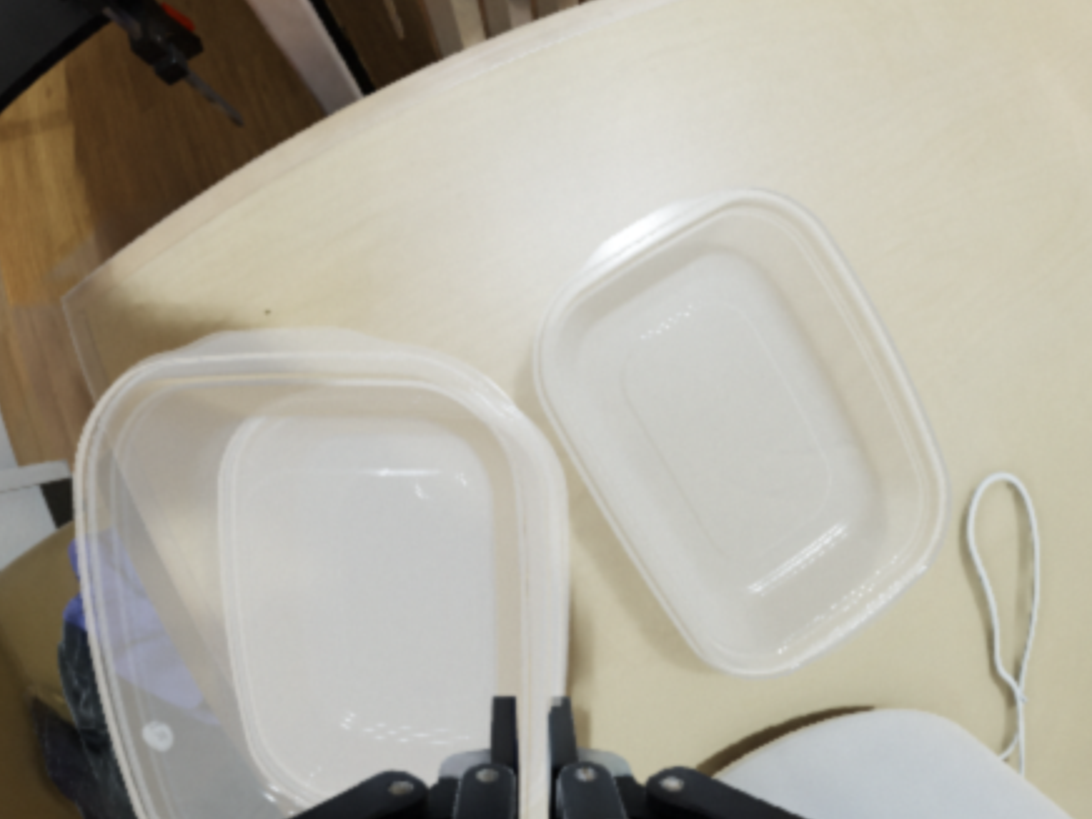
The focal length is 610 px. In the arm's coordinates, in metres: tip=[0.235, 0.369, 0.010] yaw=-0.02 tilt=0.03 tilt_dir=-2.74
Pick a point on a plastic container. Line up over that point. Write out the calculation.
Plastic container: pixel (782, 356)
Going straight down, the gripper lands at: (531, 603)
Error right in the image ≈ 0.126 m
Error up in the image ≈ 0.113 m
Image right, in the arm's axes = (cos(yaw), sin(yaw)) = (cos(-0.02), sin(-0.02)) = (1.000, -0.020)
Image up, in the arm's axes = (-sin(yaw), cos(yaw)) = (0.020, 1.000)
Move = error right · image right + error up · image up = 0.126 · (1.000, -0.020) + 0.113 · (0.020, 1.000) = (0.128, 0.110) m
Target = tip + move = (0.235, 0.369) + (0.128, 0.110) = (0.363, 0.479) m
Length of the move = √(0.128² + 0.110²) = 0.169 m
Lined up before moving (within 0.02 m)? 0.169 ≥ 0.02, so no
